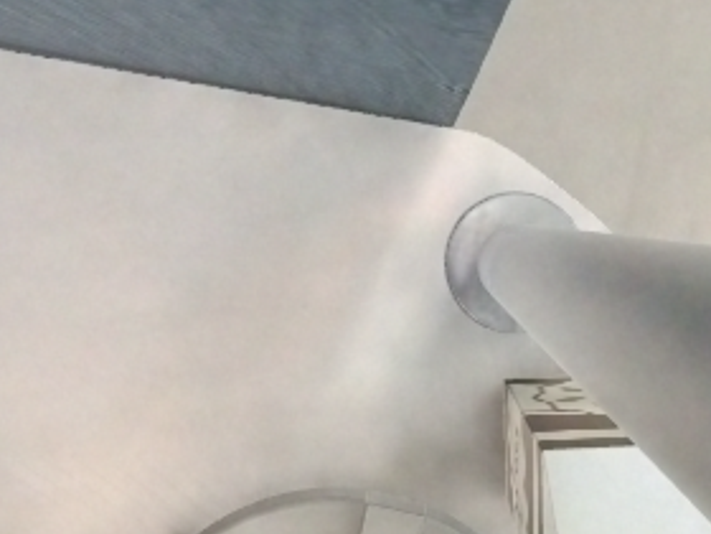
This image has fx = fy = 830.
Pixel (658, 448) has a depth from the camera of 62 mm.
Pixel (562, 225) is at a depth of 230 mm.
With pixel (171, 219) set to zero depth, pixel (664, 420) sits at -185 mm.
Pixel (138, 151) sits 243 mm from the camera.
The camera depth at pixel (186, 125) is 242 mm.
